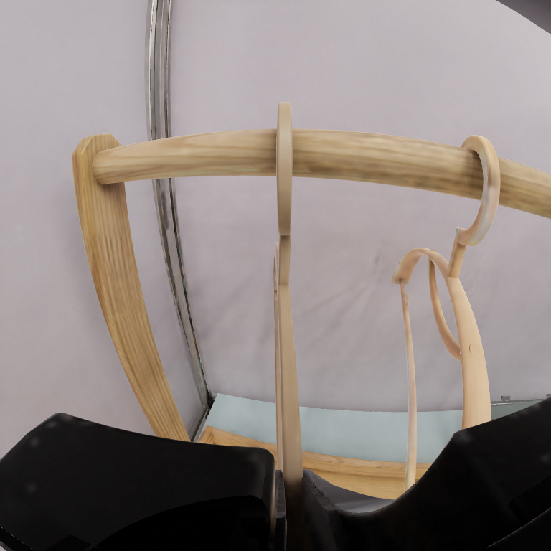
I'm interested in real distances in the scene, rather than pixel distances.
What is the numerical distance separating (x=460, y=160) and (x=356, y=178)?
59 mm

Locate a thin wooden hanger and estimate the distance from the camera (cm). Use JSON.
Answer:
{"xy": [285, 421], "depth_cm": 10.2}

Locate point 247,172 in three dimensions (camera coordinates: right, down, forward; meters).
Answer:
(-0.016, -0.059, 0.150)

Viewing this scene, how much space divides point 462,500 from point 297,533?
0.09m

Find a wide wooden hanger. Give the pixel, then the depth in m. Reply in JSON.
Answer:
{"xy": [465, 349], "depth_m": 0.102}

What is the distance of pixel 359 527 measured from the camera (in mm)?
30

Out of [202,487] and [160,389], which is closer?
[202,487]

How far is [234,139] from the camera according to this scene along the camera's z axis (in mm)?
140

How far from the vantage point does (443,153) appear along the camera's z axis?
11.3 centimetres

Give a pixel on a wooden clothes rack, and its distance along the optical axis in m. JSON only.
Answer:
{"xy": [257, 156], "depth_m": 0.139}

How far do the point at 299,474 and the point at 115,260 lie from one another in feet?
0.72

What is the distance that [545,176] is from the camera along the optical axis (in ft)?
0.32

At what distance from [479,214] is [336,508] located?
0.14 m

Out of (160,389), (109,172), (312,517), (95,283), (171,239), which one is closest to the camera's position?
(312,517)

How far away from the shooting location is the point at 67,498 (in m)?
0.009

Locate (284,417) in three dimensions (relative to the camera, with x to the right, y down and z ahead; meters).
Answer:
(0.004, 0.059, 0.103)

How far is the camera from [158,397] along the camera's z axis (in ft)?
0.96

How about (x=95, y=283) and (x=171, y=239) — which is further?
(x=171, y=239)

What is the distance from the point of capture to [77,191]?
0.564 ft

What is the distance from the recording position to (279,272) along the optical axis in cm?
17.6
